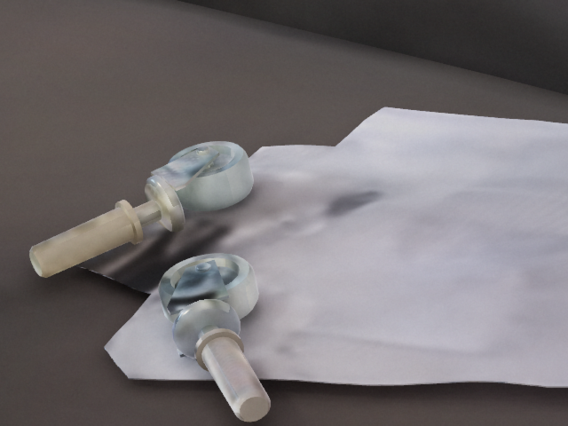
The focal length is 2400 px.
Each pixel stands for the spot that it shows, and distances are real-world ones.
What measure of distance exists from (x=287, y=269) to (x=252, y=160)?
0.121 m

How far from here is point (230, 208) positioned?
3.554 ft

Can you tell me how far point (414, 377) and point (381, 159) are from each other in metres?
0.207

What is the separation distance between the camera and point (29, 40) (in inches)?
52.99

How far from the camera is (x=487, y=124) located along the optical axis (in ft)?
3.720

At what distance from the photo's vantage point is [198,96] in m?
1.237

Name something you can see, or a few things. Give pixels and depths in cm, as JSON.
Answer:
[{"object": "caster", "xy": [218, 171], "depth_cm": 107.6}]

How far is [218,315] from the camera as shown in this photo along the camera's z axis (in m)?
0.964

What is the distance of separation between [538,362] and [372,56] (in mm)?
412

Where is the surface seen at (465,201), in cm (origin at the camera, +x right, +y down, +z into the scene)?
(8.0, -0.5, 105.2)

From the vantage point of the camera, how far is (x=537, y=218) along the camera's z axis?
3.373 ft

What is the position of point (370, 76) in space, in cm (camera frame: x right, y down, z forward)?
(4.5, -7.1, 124.7)

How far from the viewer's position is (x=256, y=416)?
912 mm

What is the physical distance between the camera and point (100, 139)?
1200mm

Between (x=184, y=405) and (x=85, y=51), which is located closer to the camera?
(x=184, y=405)

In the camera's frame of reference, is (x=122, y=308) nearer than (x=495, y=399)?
No

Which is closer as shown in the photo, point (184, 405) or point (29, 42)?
point (184, 405)

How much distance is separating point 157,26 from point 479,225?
0.376m
